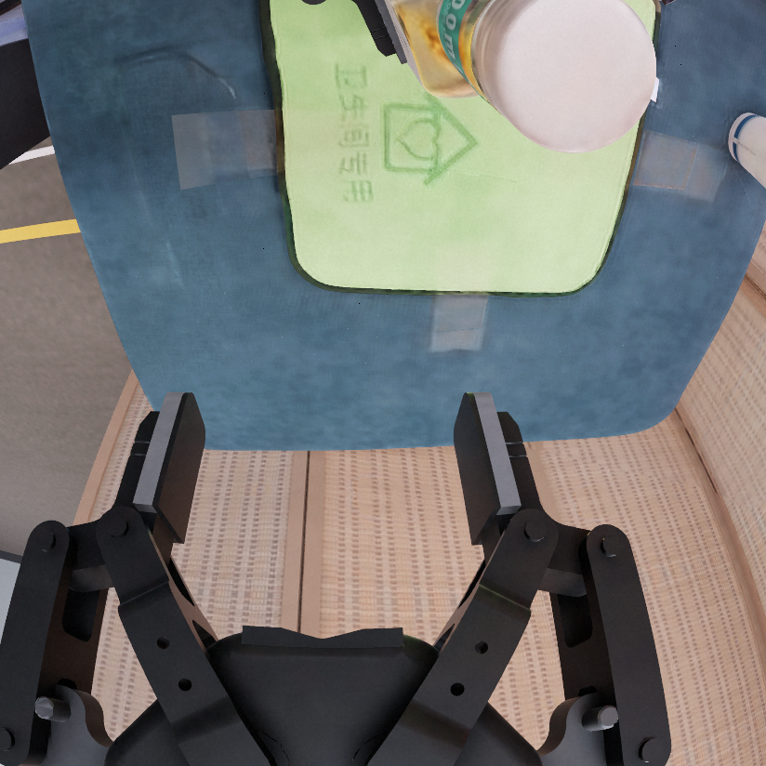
Do you know how far the fingertips are from the white paper cup located at (747,133), in inches?
17 inches
Would the hand remain short of the spot at (316,241) following a 20 inches forward move along its axis? Reply YES or NO.
NO
Can you see if the spot at (316,241) is left of the fingertips? Reply YES or NO.
YES
Is the spot at (377,61) leftward or rightward of the gripper?
Right
Are you pointing at the spot at (595,37) closely enough that the miss is under 2 inches? Reply YES or NO.
NO
Estimate how much forward motion is left before the fingertips draw level with the spot at (377,61). Answer in inches.
10 inches
